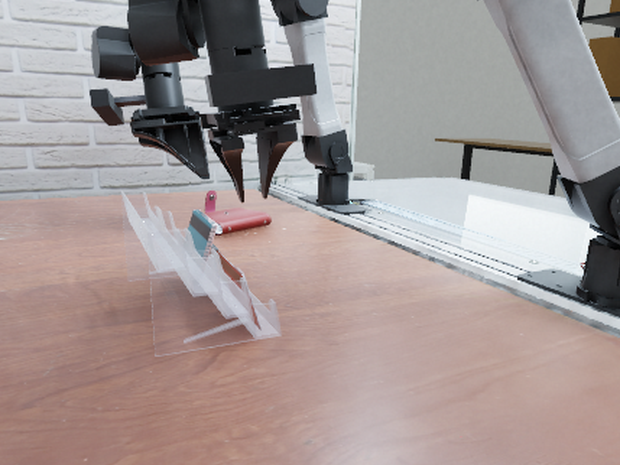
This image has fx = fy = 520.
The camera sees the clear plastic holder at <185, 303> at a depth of 39 cm.
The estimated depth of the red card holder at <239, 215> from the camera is 82 cm.
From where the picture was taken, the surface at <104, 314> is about 48 cm away.
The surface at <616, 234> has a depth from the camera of 48 cm.
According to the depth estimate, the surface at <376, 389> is 35 cm from the camera.
